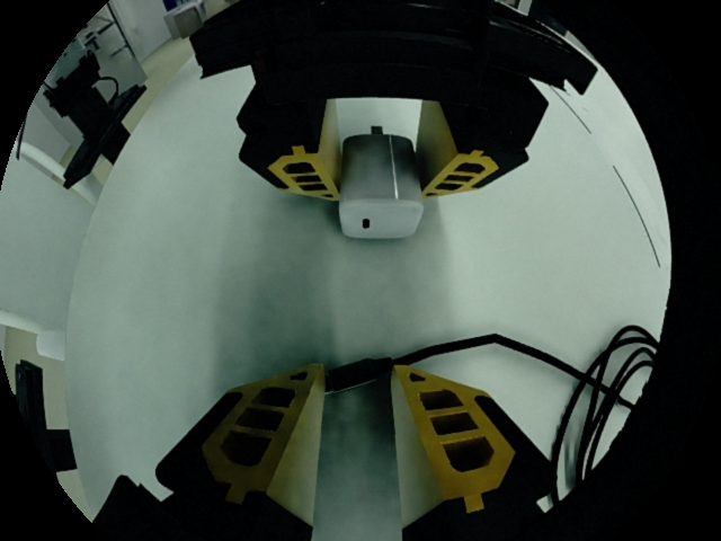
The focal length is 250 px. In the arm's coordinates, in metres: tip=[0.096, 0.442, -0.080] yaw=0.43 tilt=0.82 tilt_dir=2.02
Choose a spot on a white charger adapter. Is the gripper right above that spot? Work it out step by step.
White charger adapter: pixel (382, 160)
Where the gripper would land: (357, 372)
Error right in the image ≈ 0.011 m
Error up in the image ≈ 0.087 m
Image right, in the arm's axes = (cos(yaw), sin(yaw)) = (cos(0.43), sin(0.43)) = (0.909, 0.417)
Image up, in the arm's axes = (-sin(yaw), cos(yaw)) = (-0.417, 0.909)
Move = error right × image right + error up × image up = 0.011 × (0.909, 0.417) + 0.087 × (-0.417, 0.909) = (-0.026, 0.084) m
Goal = tip + move = (0.096, 0.442) + (-0.026, 0.084) = (0.070, 0.526) m
Distance to move = √((-0.026)² + 0.084²) = 0.088 m
Lined up (within 0.02 m)? 0.088 ≥ 0.02, so no
